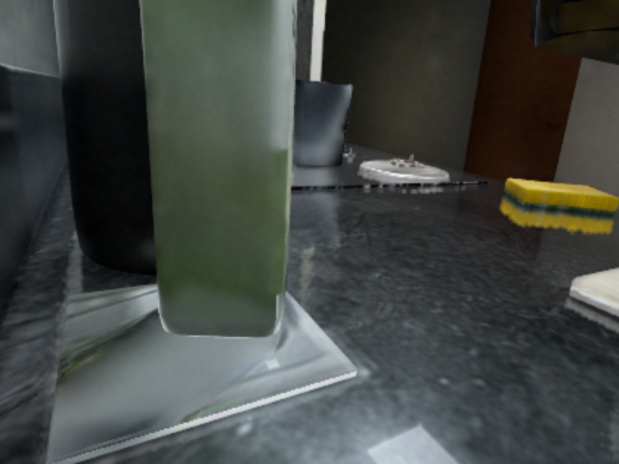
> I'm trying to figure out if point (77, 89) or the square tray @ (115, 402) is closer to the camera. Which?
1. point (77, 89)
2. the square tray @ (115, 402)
2
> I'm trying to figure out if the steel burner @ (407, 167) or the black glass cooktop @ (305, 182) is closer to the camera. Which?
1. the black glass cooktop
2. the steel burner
1
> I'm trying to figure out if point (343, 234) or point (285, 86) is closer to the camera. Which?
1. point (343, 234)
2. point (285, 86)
2
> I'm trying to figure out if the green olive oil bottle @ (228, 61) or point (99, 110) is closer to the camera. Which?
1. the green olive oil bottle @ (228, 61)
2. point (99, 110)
1
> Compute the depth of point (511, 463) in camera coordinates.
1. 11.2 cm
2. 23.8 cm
1
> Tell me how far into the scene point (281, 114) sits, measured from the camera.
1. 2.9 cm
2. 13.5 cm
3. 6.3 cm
2
